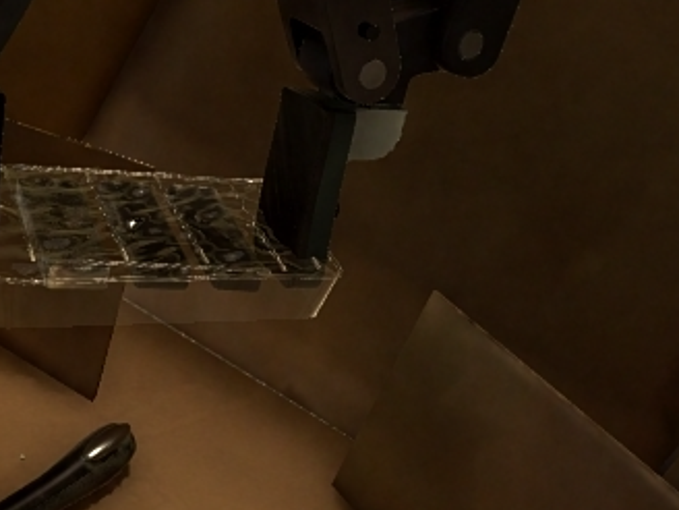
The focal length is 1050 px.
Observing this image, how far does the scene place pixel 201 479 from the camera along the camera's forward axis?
0.359 metres

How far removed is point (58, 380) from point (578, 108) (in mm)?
213

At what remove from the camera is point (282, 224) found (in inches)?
8.27

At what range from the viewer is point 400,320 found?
0.401 m

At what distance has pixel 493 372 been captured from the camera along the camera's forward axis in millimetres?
315

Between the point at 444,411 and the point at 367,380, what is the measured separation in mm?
74

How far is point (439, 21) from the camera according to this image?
0.656 feet

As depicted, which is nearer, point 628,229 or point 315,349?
point 628,229

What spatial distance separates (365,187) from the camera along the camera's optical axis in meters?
0.411

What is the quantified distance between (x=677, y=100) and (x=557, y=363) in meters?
0.098

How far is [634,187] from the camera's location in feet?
1.247

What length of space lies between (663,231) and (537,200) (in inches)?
1.72

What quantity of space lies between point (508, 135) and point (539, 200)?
0.026 metres

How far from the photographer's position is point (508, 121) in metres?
0.396

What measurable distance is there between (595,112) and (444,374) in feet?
0.388

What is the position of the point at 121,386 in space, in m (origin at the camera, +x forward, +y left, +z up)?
(0.390, 0.083, -0.050)

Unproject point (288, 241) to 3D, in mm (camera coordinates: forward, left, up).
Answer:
(208, 10, 3)

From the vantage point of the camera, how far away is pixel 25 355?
0.387 metres

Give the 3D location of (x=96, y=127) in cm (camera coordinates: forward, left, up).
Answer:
(45.2, 10.6, 5.6)
